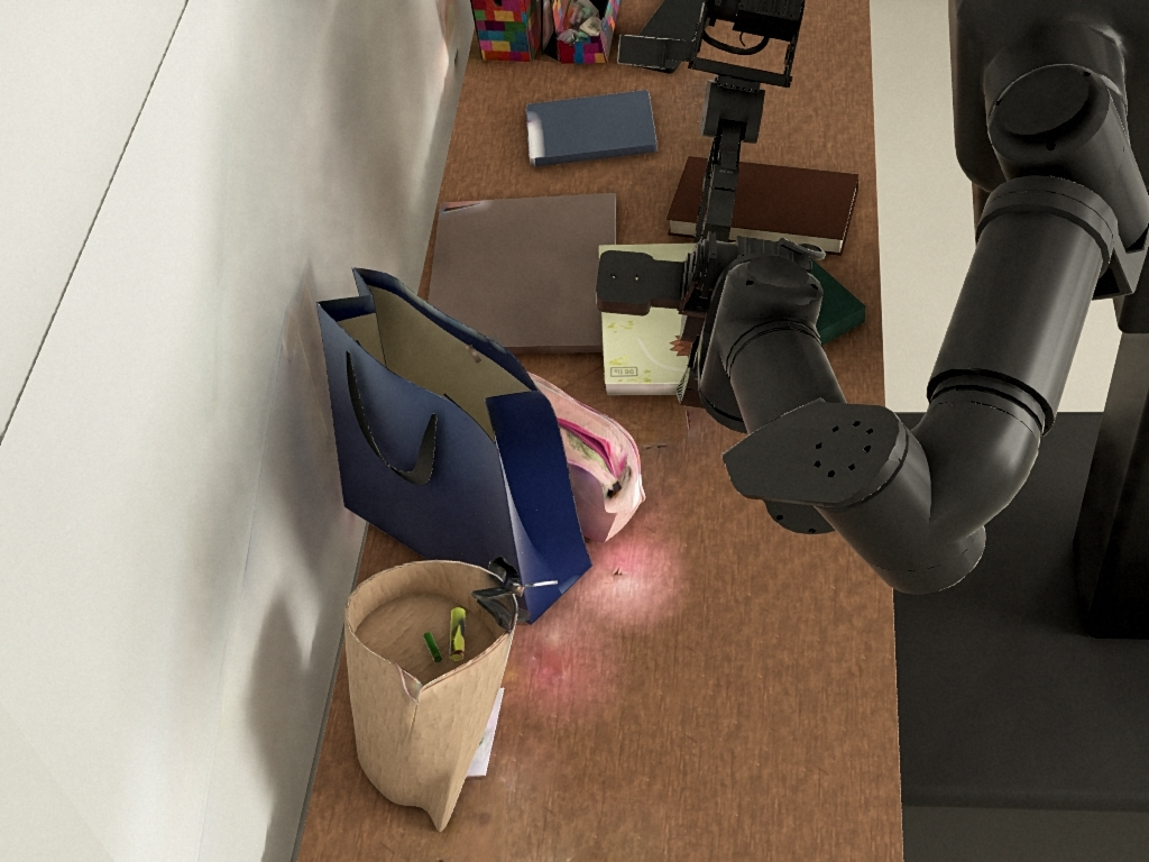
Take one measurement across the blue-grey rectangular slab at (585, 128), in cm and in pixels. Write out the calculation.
Actual span: about 15.0 cm
Edges: (527, 135), (653, 120)
Apparent span = sqrt((653 - 527)^2 + (135 - 120)^2) = 127 px
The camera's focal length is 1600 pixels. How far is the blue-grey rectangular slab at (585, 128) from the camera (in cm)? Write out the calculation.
Depth = focal length * actual span / apparent span = 1600 * 15.0 / 127 = 189.0 cm
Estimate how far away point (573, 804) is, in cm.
133.8
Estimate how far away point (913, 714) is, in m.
1.84
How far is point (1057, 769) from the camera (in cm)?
177.8
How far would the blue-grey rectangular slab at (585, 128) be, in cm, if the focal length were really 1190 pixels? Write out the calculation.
Depth = focal length * actual span / apparent span = 1190 * 15.0 / 127 = 140.6 cm
